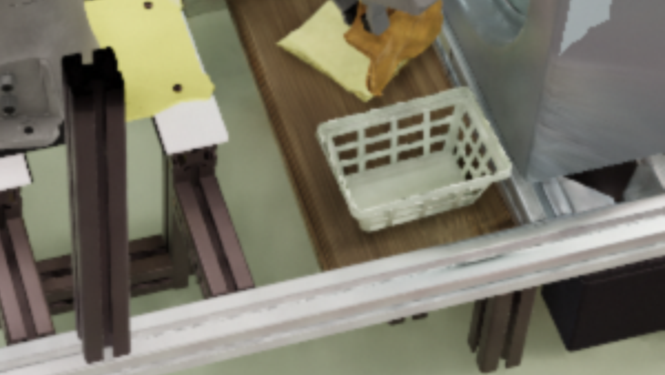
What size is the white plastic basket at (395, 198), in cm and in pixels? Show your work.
Real size ≈ 14.9 cm
Edge pixels: (337, 179), (496, 136)
Size in pixels = √((496 − 337)² + (179 − 136)²) = 165 px
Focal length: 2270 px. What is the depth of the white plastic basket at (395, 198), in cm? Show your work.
Depth = focal length × real size / size in pixels = 2270 × 14.9 / 165 = 205.0 cm
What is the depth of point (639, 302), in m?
2.034
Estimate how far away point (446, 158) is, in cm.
205.6
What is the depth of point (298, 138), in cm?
207.7
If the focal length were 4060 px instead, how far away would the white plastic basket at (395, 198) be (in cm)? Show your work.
Depth = focal length × real size / size in pixels = 4060 × 14.9 / 165 = 366.6 cm
